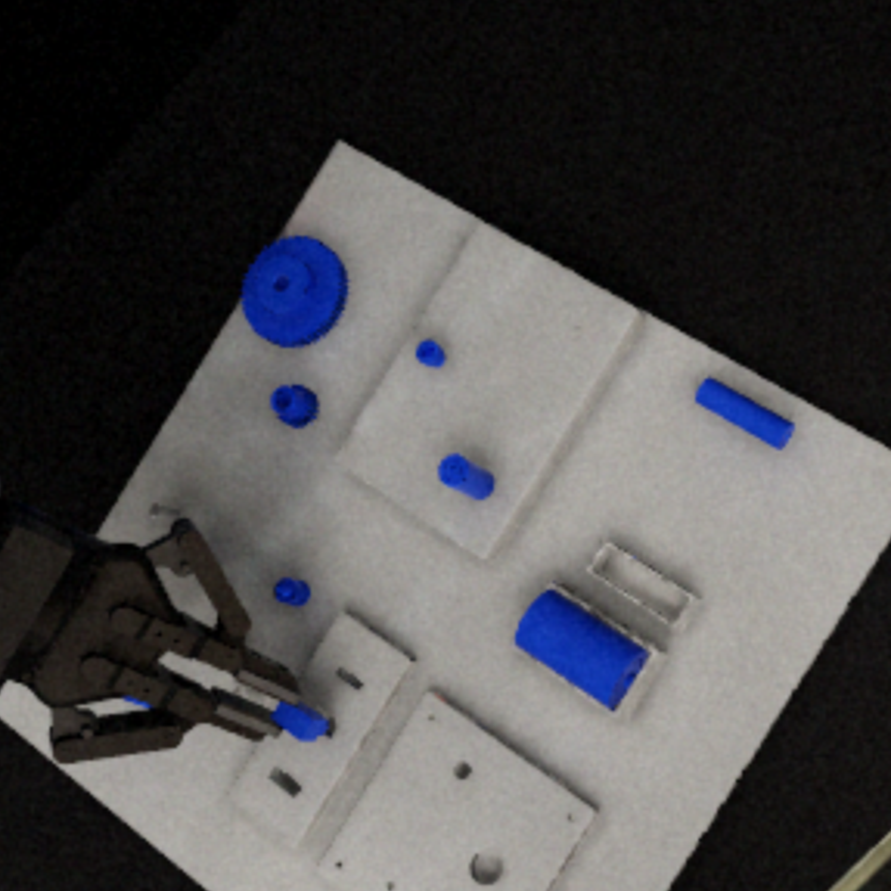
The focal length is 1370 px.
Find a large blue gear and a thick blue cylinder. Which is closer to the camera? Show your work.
Large blue gear: at (299, 296), depth ≈ 74.6 cm
Thick blue cylinder: at (572, 637), depth ≈ 65.9 cm
Comparison: 65.9 < 74.6
Closer to the camera: thick blue cylinder
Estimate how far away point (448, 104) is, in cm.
76.9
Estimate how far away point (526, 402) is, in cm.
70.6
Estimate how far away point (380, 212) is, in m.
0.763
